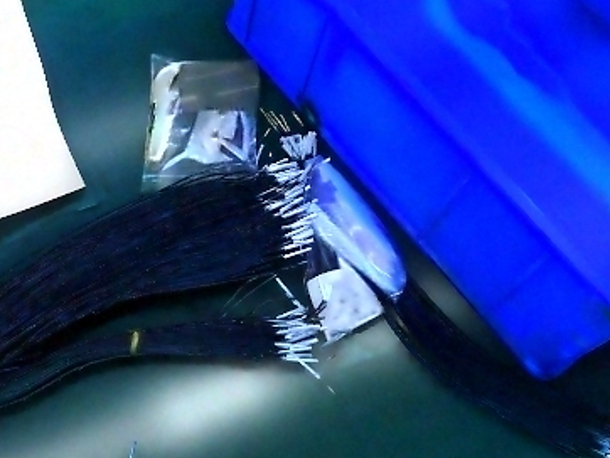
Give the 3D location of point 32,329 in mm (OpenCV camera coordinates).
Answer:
(-188, 69, 569)

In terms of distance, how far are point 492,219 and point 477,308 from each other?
0.327ft

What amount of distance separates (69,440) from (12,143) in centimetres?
23.4

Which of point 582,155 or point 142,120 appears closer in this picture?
point 142,120

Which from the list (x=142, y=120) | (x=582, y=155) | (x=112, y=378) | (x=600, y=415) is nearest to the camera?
(x=112, y=378)

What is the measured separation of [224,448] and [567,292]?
0.841 feet

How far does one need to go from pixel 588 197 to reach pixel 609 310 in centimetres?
21.9

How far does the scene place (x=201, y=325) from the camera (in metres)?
0.60

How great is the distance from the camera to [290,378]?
61.7 cm

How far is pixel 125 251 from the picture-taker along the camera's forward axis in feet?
1.98

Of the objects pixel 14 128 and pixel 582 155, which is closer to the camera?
pixel 14 128

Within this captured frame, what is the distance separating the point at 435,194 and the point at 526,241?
0.271ft

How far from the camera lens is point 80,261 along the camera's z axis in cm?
59.6

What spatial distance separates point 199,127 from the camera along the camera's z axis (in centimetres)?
67.9

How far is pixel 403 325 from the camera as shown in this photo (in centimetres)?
65.1

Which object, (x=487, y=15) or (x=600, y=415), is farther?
(x=487, y=15)

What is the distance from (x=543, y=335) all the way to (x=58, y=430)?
1.150 feet

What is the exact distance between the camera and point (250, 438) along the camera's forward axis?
59.4 centimetres

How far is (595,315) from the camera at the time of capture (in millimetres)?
557

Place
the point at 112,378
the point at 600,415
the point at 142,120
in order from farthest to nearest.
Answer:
the point at 142,120 > the point at 600,415 > the point at 112,378

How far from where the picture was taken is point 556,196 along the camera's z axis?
28.35 inches

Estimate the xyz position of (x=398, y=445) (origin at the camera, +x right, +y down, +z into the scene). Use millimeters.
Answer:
(67, 157, 612)

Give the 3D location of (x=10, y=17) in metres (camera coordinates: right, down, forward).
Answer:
(-0.250, -0.180, 0.700)
